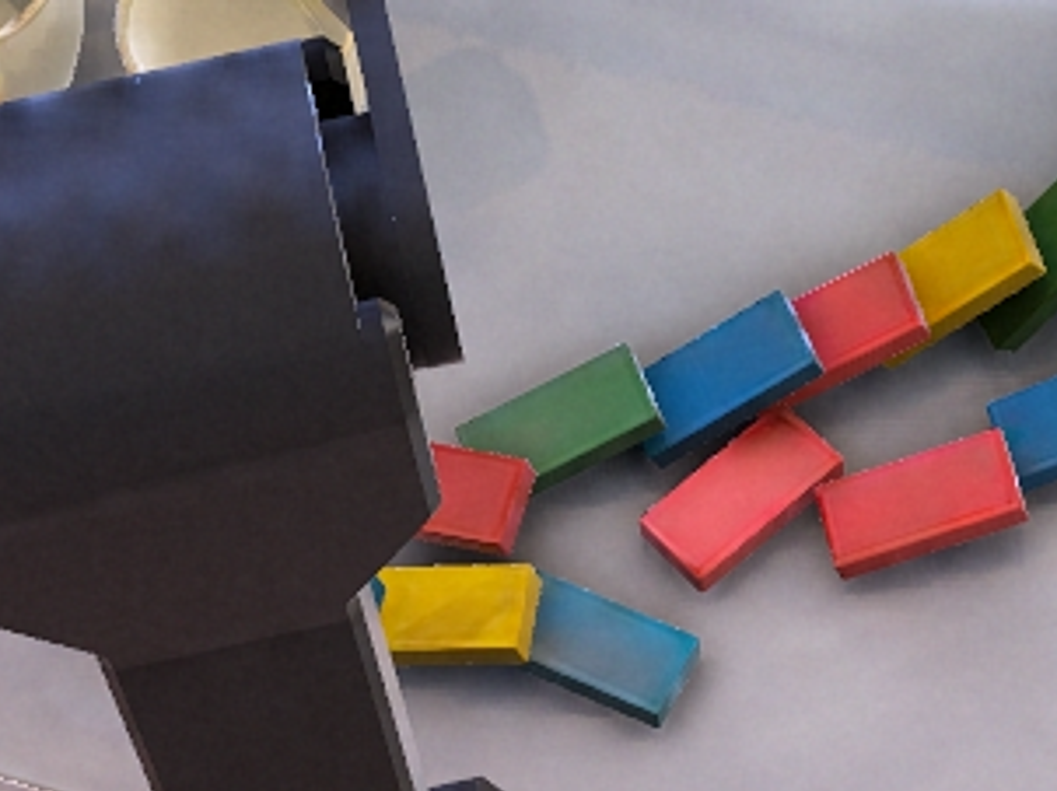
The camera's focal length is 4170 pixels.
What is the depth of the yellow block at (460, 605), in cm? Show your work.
Actual span ≈ 2.2 cm
Edges: (460, 567), (460, 664)
Span in pixels = 664 - 567 = 97 px
Distance = focal length × actual span / span in pixels = 4170 × 2.2 / 97 = 94.6 cm
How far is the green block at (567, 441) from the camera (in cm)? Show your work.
Actual span ≈ 2.3 cm
Edges: (540, 385), (583, 472)
Span in pixels = √((583 - 540)² + (472 - 385)²) = 97 px
Distance = focal length × actual span / span in pixels = 4170 × 2.3 / 97 = 98.9 cm
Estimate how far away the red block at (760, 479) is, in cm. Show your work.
Actual span ≈ 4.5 cm
Edges: (666, 559), (816, 434)
Span in pixels = √((816 - 666)² + (559 - 434)²) = 195 px
Distance = focal length × actual span / span in pixels = 4170 × 4.5 / 195 = 96.2 cm
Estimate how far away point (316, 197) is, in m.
0.52
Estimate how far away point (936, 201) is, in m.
0.98
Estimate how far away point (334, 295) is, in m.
0.53
